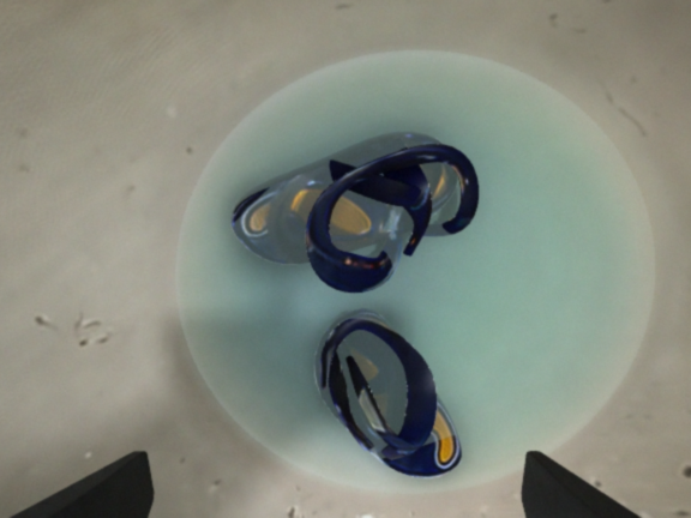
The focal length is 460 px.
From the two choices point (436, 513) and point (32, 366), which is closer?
point (32, 366)

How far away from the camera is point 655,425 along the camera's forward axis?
11.04 inches

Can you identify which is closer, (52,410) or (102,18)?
(102,18)

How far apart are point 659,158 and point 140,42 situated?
25.4 centimetres

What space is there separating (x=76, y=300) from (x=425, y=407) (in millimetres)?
207

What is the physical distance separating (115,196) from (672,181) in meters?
0.291

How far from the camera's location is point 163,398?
0.299 meters

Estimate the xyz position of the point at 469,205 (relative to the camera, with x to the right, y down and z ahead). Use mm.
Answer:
(69, -30, 255)

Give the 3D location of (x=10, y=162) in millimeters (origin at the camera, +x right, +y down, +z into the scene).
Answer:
(-133, -38, 191)

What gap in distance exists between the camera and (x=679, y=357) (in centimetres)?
27.0

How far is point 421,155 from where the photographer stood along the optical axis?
240 millimetres

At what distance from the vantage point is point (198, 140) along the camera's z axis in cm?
25.3

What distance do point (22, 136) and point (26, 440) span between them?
14.9 cm

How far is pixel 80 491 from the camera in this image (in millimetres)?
88

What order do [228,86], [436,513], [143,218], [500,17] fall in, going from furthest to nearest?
[436,513], [143,218], [228,86], [500,17]

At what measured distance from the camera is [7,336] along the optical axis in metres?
0.224

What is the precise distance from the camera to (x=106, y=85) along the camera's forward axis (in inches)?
7.85
